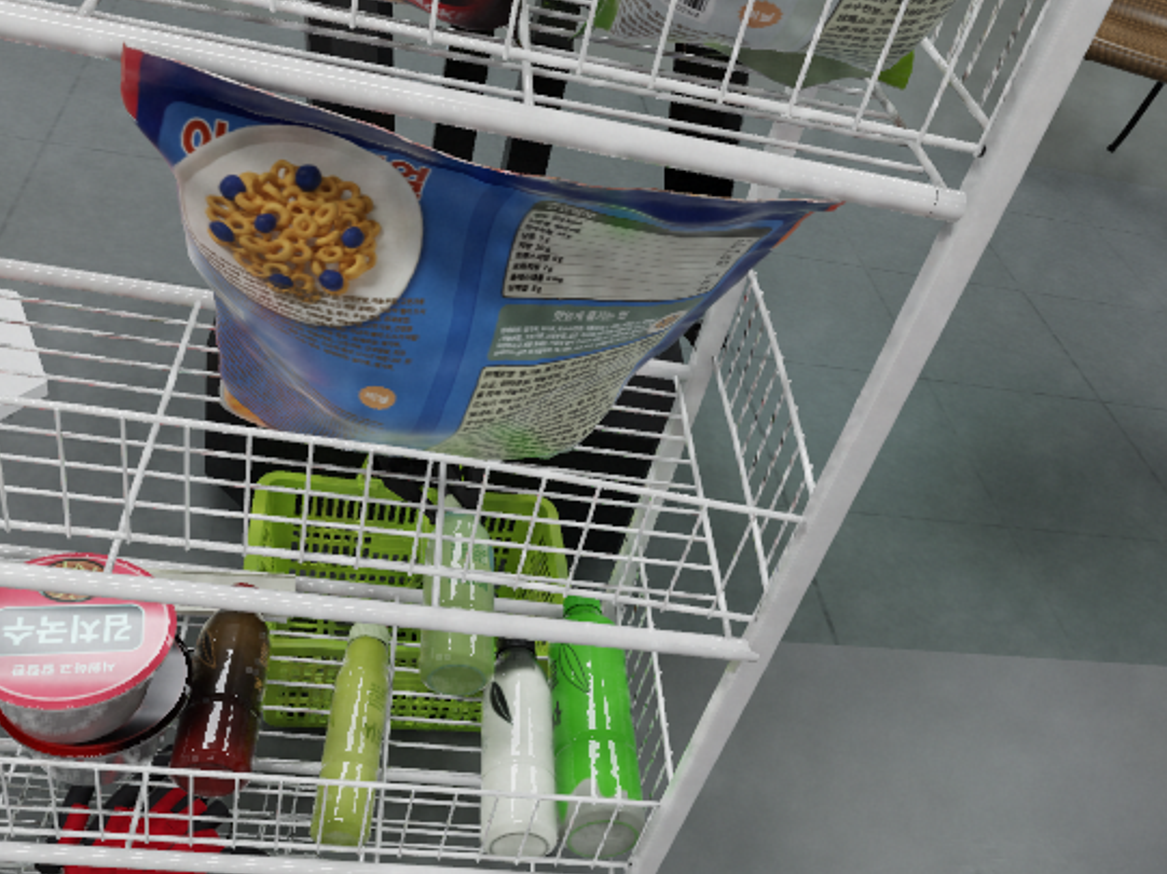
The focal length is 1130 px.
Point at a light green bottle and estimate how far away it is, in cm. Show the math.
Position in the image: (361, 706)
Edges: (330, 705), (385, 713)
Size in pixels = √((385 - 330)² + (713 - 705)²) = 56 px
Physical size ≈ 4.0 cm
Distance = focal length × physical size / size in pixels = 1130 × 4.0 / 56 = 80.7 cm
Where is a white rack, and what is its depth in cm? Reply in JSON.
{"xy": [999, 180], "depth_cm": 43.1}
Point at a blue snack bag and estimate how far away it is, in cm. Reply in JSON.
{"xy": [559, 277], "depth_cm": 51.0}
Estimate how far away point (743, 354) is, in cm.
205.0
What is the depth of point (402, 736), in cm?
128.1
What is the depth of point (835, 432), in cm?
193.6
